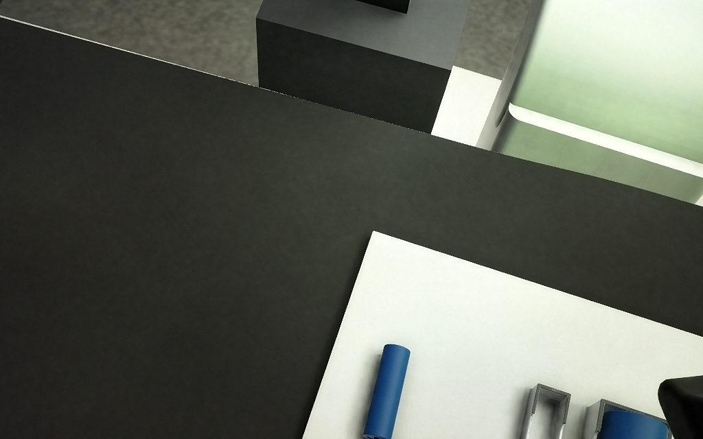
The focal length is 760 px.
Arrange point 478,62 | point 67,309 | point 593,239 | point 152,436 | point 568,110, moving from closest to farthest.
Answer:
1. point 152,436
2. point 67,309
3. point 593,239
4. point 568,110
5. point 478,62

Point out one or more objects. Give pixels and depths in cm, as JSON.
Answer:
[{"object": "blue rod", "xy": [397, 369], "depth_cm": 40.2}]

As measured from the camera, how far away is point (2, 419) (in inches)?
15.53

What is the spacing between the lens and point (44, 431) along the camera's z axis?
39.4 centimetres

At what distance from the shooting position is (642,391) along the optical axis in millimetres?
423

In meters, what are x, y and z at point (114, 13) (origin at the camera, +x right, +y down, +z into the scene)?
(-0.495, -0.432, 1.598)

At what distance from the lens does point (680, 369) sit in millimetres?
431

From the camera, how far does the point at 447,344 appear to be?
426 mm

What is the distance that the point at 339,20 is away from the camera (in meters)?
0.533

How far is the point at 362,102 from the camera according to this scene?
0.581 metres

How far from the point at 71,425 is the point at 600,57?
1.506 feet

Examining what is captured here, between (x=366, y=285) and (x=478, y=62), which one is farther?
(x=478, y=62)

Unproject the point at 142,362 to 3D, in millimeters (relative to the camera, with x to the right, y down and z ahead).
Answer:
(-113, 78, 414)

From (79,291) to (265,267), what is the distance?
0.343 feet

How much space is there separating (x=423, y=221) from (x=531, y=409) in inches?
5.02

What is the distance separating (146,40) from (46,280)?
123.9 centimetres

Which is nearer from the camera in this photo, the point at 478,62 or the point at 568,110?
the point at 568,110

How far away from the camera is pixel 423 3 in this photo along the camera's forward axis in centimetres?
54.6
